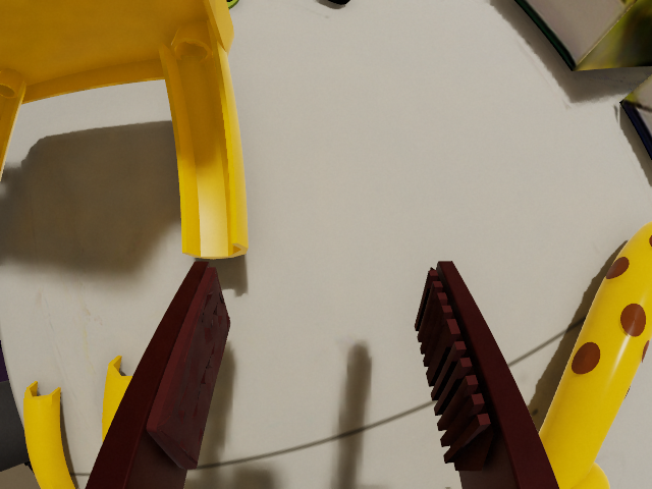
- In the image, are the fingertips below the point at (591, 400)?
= no
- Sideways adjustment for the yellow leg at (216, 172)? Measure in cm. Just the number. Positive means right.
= -4.2
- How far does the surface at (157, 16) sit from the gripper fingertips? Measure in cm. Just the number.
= 12.1
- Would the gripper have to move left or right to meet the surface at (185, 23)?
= left
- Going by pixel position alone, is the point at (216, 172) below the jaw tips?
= no
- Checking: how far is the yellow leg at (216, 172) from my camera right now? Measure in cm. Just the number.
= 12.1
